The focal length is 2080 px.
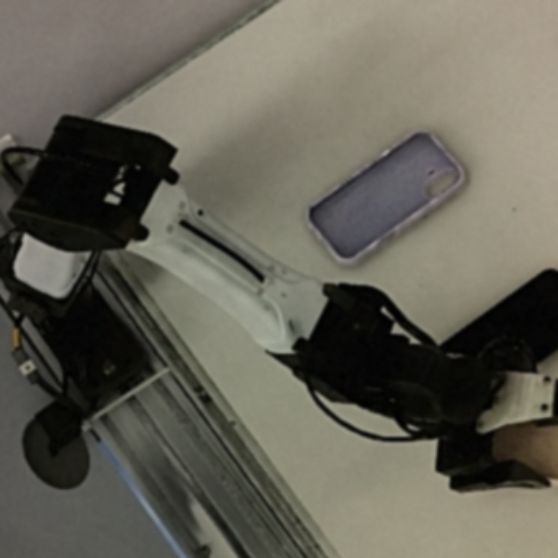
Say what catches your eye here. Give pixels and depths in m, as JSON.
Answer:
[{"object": "purple phone case", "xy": [387, 200], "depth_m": 2.039}]

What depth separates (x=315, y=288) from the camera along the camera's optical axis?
1.68 m

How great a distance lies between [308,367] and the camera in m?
1.69

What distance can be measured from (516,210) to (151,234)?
0.53 m

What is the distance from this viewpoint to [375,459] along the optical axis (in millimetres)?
1940

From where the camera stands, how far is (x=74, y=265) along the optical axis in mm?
1795

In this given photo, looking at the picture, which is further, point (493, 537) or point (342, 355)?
point (493, 537)

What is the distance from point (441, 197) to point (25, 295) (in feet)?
1.38

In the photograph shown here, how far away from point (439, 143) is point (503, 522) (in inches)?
15.30

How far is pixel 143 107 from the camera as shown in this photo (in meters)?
2.13

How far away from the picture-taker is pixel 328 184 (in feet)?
6.77

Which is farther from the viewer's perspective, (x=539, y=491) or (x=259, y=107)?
(x=259, y=107)

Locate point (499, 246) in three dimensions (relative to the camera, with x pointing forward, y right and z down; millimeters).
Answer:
(2004, 213, -32)

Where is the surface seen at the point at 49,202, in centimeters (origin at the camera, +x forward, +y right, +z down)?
(161.3, -17.7, -6.0)

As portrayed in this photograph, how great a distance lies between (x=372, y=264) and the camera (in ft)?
6.63

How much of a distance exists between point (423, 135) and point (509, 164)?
0.09m

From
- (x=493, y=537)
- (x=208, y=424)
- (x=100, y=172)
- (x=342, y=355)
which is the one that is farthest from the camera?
(x=208, y=424)

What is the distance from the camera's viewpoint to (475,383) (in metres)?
1.68
